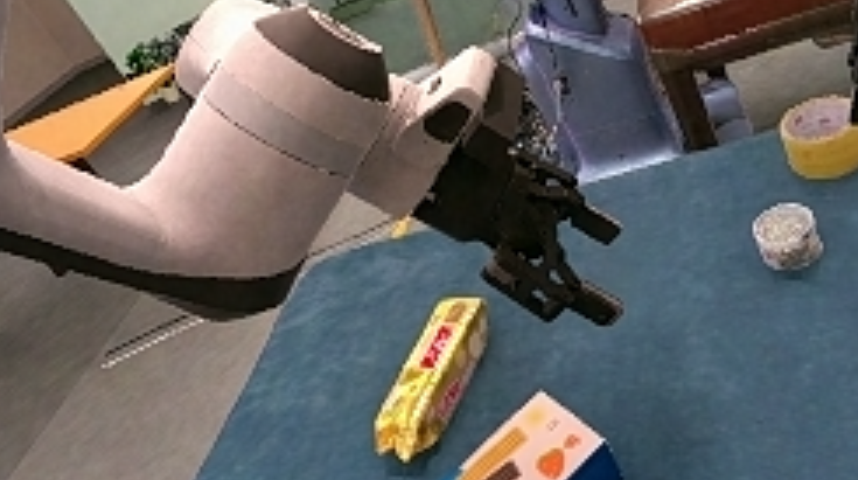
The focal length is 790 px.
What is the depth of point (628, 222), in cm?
99.4
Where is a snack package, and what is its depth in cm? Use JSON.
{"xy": [436, 387], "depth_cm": 82.2}
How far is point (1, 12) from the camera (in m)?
0.279
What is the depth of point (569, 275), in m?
0.542
